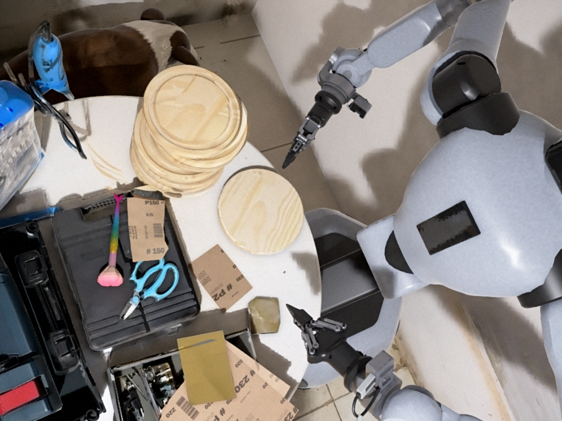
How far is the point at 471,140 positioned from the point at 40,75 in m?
0.734

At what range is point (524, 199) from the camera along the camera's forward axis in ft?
3.097

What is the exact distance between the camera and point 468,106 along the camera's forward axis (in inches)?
38.79

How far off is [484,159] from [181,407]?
701 millimetres

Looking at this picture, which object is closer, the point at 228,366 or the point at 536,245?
the point at 536,245

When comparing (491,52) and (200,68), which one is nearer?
(491,52)

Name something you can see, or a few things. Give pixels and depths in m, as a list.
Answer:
- stacked wooden board (193, 113): 1.232 m
- olive yellow block (259, 316): 1.319 m
- pale round wooden board (262, 214): 1.384 m
- light blue scissors (138, 294): 1.191 m

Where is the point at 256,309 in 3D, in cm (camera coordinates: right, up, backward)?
(-5.3, -21.7, -132.1)

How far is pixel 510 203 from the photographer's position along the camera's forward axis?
945 millimetres

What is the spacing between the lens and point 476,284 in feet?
3.352

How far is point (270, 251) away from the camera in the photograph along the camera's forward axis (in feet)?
4.470

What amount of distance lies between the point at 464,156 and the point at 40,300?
750mm

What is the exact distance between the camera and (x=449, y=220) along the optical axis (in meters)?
1.008

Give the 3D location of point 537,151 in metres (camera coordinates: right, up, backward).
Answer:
(0.403, 0.094, -0.952)

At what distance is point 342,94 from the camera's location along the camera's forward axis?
4.620 ft

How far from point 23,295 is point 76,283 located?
105mm

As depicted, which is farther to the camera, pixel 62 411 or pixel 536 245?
pixel 62 411

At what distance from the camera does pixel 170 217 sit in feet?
4.176
